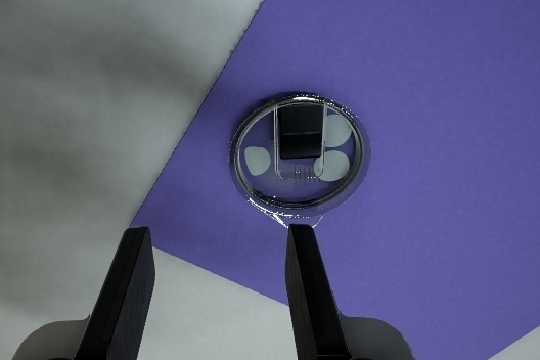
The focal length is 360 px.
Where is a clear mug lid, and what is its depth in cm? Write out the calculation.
Position in the image: (312, 166)
Edge pixels: (251, 204), (348, 108)
Span in the image = sqrt((348 - 251)^2 + (204 - 108)^2) = 136 px
True span ≈ 8.1 cm
Distance from the camera = focal length * true span / span in the image = 360 * 8.1 / 136 = 21.4 cm
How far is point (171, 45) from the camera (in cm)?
19.7
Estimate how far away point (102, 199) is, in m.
0.245
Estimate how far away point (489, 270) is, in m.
0.265
